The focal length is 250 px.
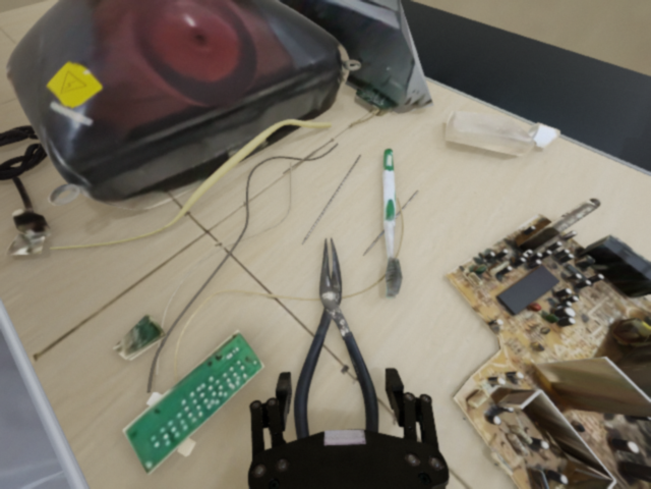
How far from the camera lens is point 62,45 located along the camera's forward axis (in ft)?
0.753

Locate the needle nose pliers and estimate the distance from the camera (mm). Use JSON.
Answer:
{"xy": [331, 311], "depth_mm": 216}

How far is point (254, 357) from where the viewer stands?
7.82 inches

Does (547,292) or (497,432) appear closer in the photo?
(497,432)

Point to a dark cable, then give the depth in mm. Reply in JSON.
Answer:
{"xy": [25, 224], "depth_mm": 251}

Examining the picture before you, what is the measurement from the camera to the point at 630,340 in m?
0.204

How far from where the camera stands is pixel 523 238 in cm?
25.8

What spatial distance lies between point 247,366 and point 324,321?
6.9cm

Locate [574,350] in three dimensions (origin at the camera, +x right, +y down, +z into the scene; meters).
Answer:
(0.204, 0.087, 0.205)

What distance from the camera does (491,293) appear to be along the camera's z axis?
22.9cm

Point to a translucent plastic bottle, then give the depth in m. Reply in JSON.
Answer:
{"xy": [513, 138], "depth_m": 0.314}

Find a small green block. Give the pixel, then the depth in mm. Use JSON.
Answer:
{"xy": [138, 337], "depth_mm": 207}

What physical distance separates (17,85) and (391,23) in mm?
414

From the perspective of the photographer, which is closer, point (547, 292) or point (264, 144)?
point (547, 292)

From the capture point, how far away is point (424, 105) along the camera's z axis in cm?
35.8

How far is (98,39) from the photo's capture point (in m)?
0.217

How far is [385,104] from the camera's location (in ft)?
1.200

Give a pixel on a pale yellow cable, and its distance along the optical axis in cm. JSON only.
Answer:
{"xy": [327, 124], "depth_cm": 34.2}

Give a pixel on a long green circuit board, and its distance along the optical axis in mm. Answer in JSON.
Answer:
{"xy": [228, 369], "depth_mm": 193}

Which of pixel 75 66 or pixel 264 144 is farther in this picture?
pixel 264 144

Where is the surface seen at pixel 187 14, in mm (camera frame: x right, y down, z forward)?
(-128, -213, 232)

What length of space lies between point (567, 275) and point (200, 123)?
0.379 m

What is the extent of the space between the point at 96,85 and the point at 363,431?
12.83 inches
